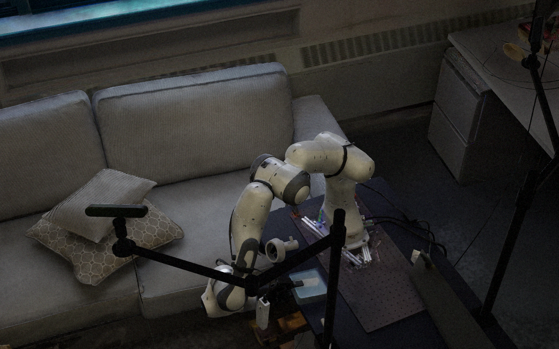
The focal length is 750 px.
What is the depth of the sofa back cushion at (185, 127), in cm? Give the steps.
Real size ≈ 91.6 cm
Edges: (102, 142), (293, 109)
Size in the image = √((293 - 102)² + (142 - 109)²) = 194 px
Depth = focal length × real size / size in the image = 750 × 91.6 / 194 = 354.1 cm
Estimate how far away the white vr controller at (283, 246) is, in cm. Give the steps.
Real size ≈ 13.0 cm
Edges: (266, 255), (296, 240)
Size in the image = √((296 - 266)² + (255 - 240)²) = 34 px
Depth = focal length × real size / size in the image = 750 × 13.0 / 34 = 286.8 cm
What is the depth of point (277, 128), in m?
3.645
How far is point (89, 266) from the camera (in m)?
3.030
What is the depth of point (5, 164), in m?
3.279
